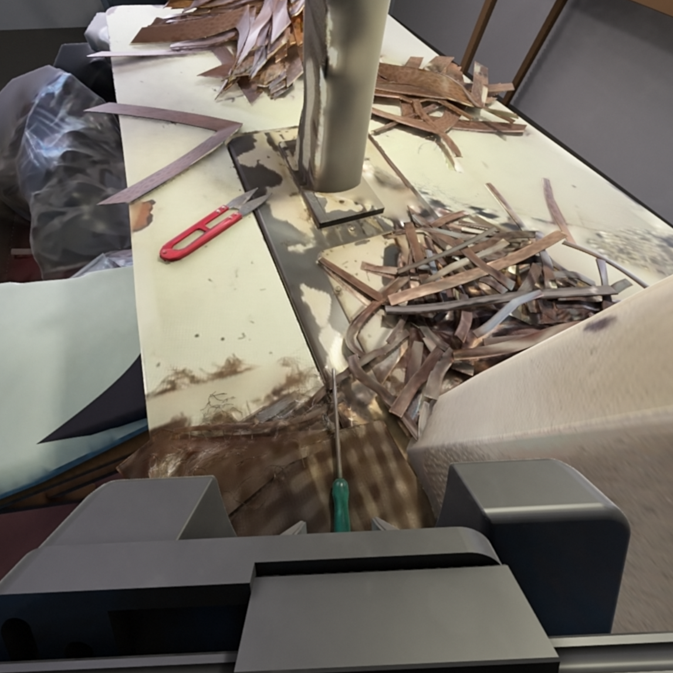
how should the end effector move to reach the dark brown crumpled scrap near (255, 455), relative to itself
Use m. 0.049 meters left; 0.004 meters up; 0.042 meters forward
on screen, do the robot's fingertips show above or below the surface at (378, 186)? below
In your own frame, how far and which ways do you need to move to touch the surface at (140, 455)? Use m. 0.121 meters left; 0.002 meters up; 0.045 meters forward
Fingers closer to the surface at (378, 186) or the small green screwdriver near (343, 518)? the small green screwdriver near (343, 518)
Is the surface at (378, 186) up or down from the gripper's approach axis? up
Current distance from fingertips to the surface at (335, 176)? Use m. about 0.286 meters
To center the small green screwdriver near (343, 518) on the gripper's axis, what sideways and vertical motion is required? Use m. 0.003 meters right; 0.013 meters down
